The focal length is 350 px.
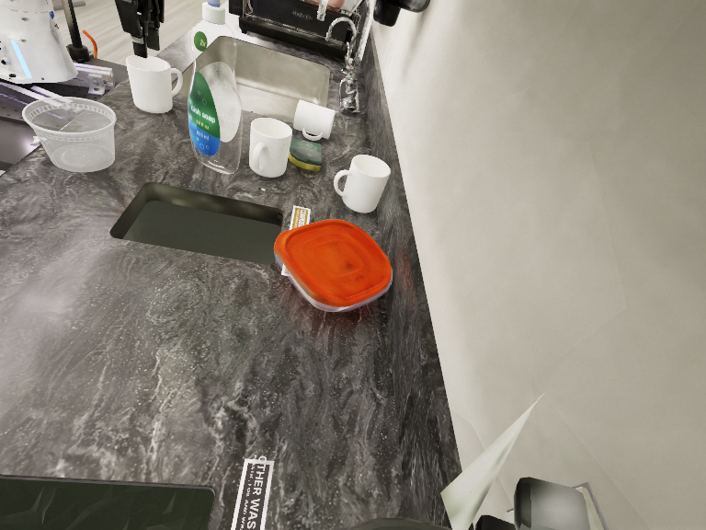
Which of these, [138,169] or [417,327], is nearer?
[417,327]

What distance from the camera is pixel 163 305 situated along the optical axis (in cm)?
45.5

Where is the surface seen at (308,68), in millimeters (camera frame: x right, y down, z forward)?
(-163, -719, 1291)

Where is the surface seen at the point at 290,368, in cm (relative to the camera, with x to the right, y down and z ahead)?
(-7.8, 13.0, 44.3)

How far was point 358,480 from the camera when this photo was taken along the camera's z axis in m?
0.376

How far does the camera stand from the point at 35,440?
32.7 centimetres

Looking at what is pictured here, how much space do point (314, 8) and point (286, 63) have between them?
0.659 feet

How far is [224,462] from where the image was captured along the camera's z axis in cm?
35.5

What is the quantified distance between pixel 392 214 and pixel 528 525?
19.29 inches

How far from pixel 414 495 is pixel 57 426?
1.165 feet

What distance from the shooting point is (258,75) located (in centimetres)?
130.4

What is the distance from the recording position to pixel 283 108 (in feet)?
4.181

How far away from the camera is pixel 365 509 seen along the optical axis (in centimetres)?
36.0

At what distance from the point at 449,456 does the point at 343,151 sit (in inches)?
28.47

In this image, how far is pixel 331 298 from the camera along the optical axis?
47.1 centimetres

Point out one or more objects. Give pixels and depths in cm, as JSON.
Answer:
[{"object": "white mug", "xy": [146, 88], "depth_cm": 71.4}, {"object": "yellow green sponge", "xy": [309, 153], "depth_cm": 78.0}, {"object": "clear container", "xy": [77, 144], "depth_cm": 54.0}, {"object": "clear plastic bottle", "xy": [217, 67], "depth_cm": 55.0}]

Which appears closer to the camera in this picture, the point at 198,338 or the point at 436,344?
the point at 436,344
